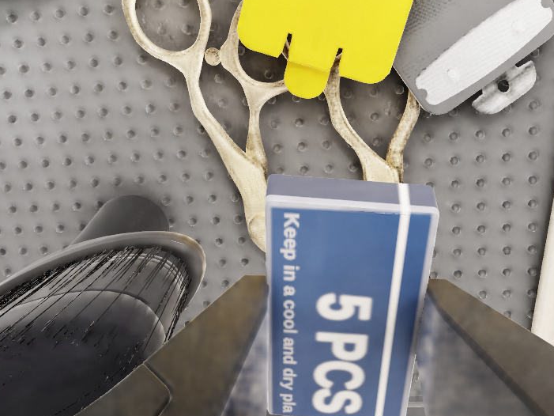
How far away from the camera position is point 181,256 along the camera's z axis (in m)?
0.162

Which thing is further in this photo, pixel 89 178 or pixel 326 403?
pixel 89 178

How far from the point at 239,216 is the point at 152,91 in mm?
51

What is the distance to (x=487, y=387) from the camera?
0.259ft

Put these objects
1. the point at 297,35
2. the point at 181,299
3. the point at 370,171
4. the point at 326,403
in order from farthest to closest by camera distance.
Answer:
the point at 370,171
the point at 297,35
the point at 181,299
the point at 326,403

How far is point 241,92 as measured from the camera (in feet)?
0.749

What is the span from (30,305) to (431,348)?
77mm

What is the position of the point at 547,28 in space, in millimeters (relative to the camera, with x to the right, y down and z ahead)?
(77, -51, 203)

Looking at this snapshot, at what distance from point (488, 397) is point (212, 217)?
174 mm

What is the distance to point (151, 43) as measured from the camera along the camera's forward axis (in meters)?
0.220

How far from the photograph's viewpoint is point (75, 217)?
251mm

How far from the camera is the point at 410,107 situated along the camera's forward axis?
0.217 metres

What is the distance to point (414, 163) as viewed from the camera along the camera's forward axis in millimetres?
231

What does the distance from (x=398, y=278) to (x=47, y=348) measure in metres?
0.059

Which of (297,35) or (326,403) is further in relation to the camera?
(297,35)

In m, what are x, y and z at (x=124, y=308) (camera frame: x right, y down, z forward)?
(-0.028, 0.018, 0.129)

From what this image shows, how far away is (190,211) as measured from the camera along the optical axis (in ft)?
0.805
